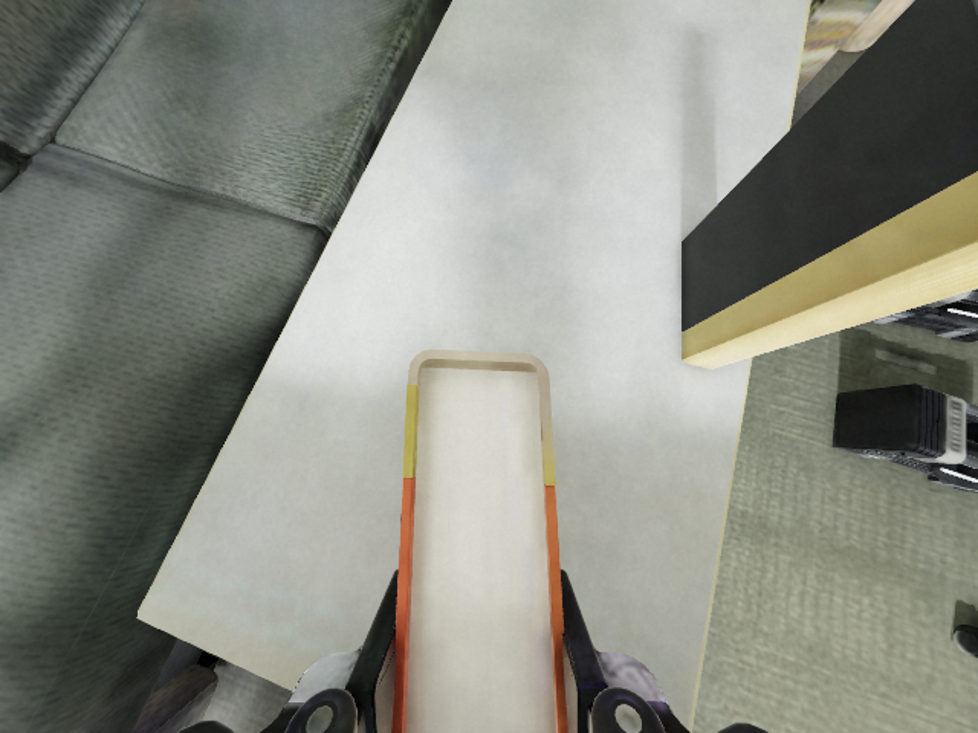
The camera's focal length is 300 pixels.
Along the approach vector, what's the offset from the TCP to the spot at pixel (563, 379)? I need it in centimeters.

25.9

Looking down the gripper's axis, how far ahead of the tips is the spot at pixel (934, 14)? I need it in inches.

3.0

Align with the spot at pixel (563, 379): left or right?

right

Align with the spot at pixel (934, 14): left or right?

right

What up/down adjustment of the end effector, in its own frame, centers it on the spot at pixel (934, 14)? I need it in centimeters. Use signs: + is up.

26.4

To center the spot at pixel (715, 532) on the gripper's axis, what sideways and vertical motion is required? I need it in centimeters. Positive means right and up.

24.0, -10.8

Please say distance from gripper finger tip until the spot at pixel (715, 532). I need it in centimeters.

33.8

